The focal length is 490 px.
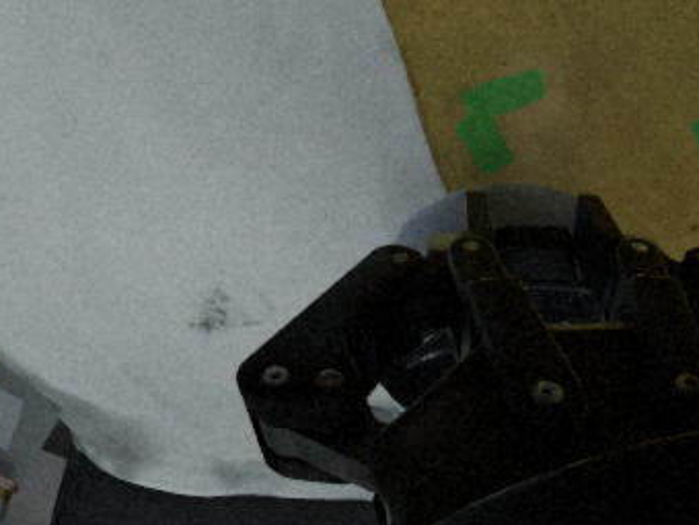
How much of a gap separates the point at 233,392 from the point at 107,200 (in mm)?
357

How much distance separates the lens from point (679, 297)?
0.087m

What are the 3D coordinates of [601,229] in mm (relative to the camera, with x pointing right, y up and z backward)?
(73, 8, -130)

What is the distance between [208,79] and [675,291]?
0.250 m

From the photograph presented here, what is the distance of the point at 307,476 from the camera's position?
95 mm

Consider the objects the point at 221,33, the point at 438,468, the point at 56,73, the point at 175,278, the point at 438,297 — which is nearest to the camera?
the point at 438,468

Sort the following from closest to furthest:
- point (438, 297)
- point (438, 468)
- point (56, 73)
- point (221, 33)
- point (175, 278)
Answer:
point (438, 468) < point (438, 297) < point (221, 33) < point (56, 73) < point (175, 278)

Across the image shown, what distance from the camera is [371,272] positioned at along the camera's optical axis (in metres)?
0.115

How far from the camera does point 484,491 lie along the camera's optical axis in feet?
0.213

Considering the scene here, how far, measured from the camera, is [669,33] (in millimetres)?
182

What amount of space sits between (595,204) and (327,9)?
15.4 cm

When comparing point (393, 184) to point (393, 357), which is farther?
point (393, 184)

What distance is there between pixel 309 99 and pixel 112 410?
89.6cm

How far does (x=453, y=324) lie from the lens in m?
0.128

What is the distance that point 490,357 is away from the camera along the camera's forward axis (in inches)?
3.43

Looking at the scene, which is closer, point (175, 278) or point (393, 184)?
point (393, 184)

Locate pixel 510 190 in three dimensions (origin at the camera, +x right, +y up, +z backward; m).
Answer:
(0.066, 0.029, -0.193)

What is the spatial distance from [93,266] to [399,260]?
42.6 centimetres

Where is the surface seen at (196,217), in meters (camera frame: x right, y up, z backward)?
(-0.115, 0.031, -0.355)

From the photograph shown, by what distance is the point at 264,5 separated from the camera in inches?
8.48

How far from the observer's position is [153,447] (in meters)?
0.924

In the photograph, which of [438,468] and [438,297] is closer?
[438,468]

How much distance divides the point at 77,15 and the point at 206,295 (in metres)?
0.271
